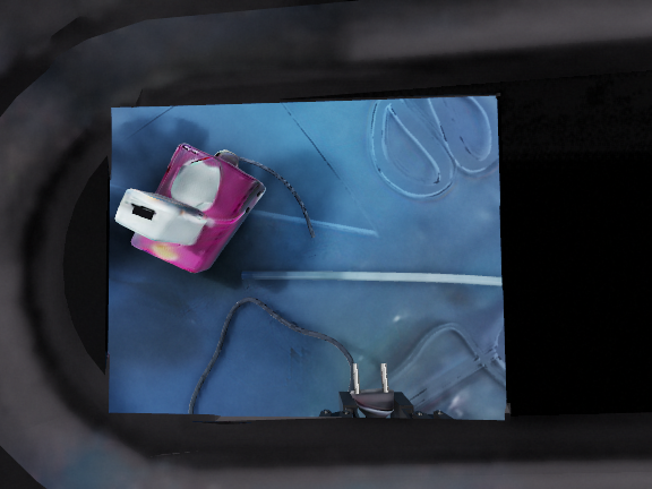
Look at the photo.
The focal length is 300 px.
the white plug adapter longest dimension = 2 inches.
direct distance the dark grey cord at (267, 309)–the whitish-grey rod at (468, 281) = 7 inches.
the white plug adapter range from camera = 8 inches.
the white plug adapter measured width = 1 inch.
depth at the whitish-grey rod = 10 inches.
